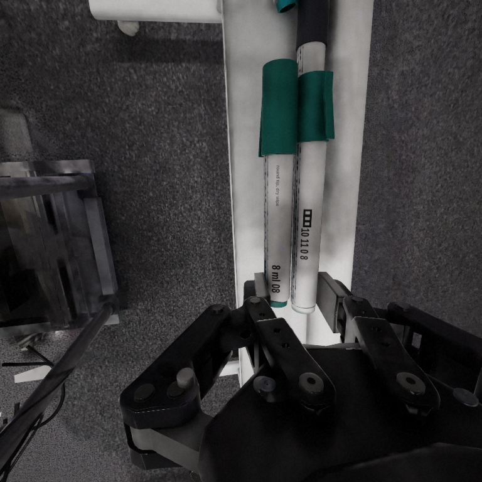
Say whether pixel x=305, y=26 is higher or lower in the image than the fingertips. higher
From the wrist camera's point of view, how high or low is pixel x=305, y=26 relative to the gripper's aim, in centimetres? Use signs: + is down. -16.1
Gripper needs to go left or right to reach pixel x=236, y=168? left
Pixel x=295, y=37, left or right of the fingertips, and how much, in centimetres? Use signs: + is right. 0.4
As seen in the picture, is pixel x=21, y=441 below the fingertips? yes
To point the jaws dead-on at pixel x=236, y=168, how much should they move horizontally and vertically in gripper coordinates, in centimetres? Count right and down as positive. -3.7, -7.7
